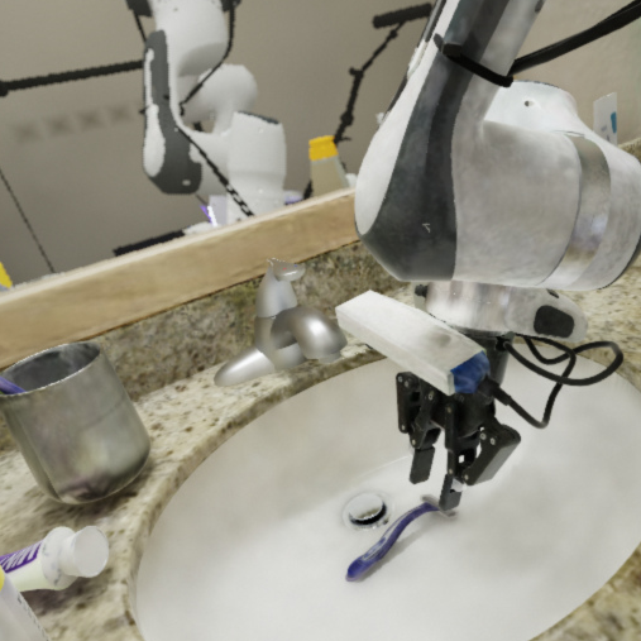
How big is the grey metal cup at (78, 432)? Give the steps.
Actual size ≈ 13.0 cm
Edges: (37, 352), (111, 494)
Size in the image = √((111 - 37)² + (494 - 352)²) = 160 px
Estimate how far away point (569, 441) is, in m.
0.555
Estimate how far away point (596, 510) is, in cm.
48.3
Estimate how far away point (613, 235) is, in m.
0.313
